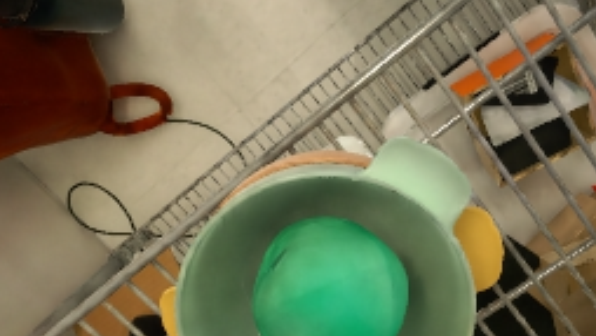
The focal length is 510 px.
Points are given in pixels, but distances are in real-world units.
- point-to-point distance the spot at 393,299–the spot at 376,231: 4.9 centimeters
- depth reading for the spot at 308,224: 21.0 centimeters
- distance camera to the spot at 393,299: 19.3 centimeters
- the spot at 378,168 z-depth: 18.3 centimeters
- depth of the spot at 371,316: 18.6 centimeters
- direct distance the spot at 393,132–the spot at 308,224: 47.7 centimeters
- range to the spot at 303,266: 18.8 centimeters
